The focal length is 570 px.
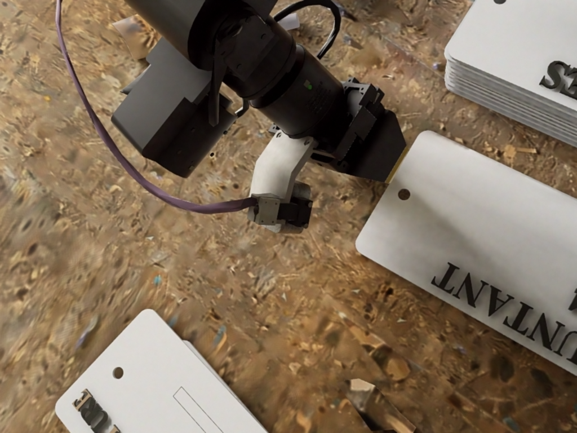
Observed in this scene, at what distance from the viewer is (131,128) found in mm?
375

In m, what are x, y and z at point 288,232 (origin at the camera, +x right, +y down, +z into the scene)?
(0.000, 0.013, 0.451)

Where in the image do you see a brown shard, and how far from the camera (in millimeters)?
(358, 394), 470 millimeters

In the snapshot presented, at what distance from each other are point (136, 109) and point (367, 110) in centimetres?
16.2

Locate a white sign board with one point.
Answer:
[199,355]

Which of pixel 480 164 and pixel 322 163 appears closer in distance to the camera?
pixel 322 163

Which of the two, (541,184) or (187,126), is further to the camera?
(541,184)

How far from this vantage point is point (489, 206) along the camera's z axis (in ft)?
1.592

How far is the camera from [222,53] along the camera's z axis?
311mm

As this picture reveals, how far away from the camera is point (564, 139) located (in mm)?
486

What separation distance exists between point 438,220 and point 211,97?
0.240 m

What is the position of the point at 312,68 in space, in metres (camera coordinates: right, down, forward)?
(0.017, -0.106, 0.408)

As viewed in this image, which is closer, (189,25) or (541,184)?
(189,25)

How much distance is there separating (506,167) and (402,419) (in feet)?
0.751

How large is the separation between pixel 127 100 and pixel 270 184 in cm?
12.6

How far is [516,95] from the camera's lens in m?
0.465

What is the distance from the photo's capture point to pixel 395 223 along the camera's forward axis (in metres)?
0.499

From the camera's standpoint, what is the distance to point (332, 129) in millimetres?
426

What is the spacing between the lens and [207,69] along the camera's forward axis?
33.6 centimetres
